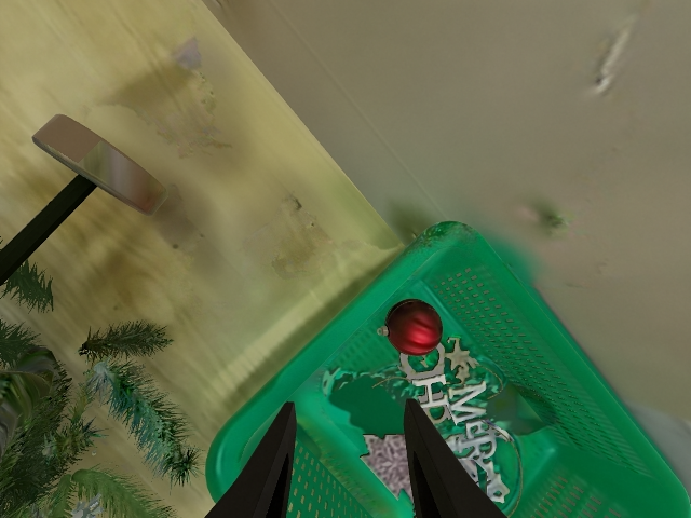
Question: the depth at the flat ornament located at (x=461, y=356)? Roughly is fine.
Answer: 0.31 meters

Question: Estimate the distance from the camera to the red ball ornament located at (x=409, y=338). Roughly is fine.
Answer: 0.25 meters

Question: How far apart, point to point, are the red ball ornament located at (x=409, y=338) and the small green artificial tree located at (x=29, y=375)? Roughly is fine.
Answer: 0.27 meters

